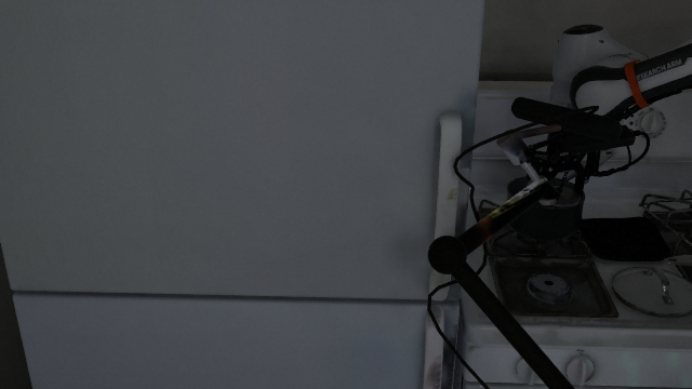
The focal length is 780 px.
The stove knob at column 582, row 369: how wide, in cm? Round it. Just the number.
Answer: 5
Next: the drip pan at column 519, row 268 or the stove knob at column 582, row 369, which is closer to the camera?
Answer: stove knob
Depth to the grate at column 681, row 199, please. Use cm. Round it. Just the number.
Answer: 182
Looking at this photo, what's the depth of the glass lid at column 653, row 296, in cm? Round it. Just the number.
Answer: 149
